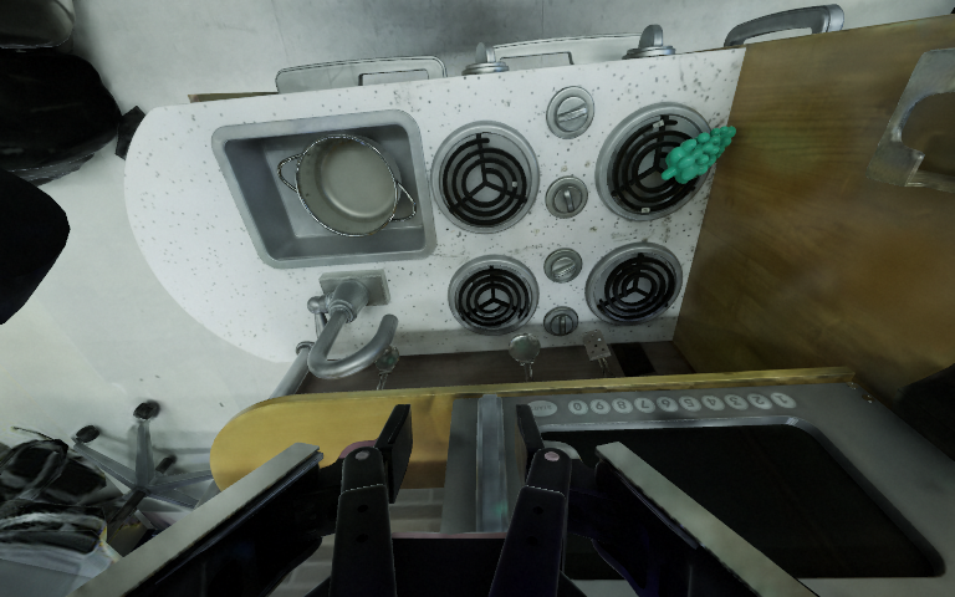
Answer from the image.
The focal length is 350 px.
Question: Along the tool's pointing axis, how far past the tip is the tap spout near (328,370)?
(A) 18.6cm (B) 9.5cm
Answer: A

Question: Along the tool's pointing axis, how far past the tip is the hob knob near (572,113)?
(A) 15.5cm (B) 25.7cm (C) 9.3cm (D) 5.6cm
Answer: B

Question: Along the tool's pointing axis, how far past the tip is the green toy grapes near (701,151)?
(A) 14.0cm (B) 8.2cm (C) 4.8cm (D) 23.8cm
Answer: D

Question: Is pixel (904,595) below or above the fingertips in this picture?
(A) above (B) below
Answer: B

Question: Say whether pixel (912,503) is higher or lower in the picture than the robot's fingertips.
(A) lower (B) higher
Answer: A

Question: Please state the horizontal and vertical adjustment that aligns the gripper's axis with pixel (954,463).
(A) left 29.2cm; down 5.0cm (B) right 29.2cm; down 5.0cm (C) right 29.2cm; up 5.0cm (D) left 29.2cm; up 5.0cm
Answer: B

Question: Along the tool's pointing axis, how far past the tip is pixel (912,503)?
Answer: 2.5cm

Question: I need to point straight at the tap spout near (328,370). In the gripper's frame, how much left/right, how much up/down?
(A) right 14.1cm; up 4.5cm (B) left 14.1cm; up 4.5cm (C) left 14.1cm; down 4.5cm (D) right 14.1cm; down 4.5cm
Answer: C

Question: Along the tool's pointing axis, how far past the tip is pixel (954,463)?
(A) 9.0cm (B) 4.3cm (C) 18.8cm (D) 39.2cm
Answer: B

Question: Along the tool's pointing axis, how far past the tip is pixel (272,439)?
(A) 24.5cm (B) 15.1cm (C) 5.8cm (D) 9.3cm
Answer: B

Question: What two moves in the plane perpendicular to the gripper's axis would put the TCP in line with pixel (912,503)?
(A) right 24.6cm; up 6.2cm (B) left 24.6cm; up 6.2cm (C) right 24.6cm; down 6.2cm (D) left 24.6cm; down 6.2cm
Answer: C

